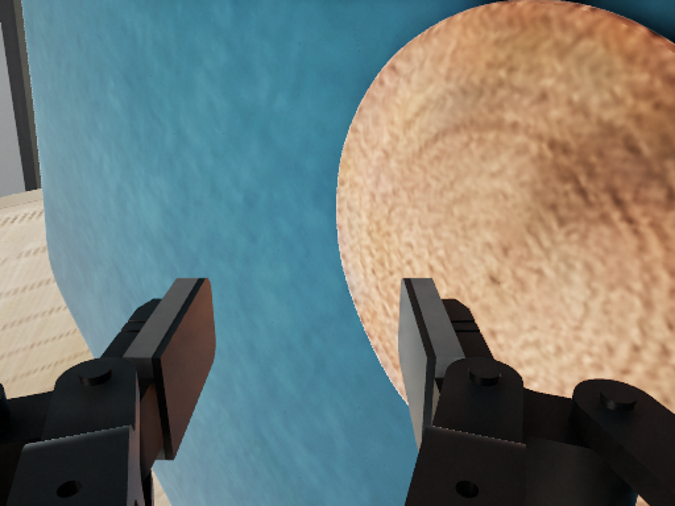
From this vantage point, how far off is the spot at pixel [663, 459]? Reply in plain English.

73 millimetres, roughly.

So how far away from us is the spot at pixel [541, 456] in this picture? Reply in plain English.

Depth: 85 millimetres.

In this picture, how far from the camera is the spot at pixel [53, 477]? Reply in plain English.

I'd say 63 millimetres.

What's the distance between the spot at pixel [368, 120] and the spot at pixel [397, 303]? Reply in plain English.

Around 67 millimetres, point to point.

depth of the spot at pixel [397, 303]
Reply in plain English.

Somewhere near 211 millimetres.

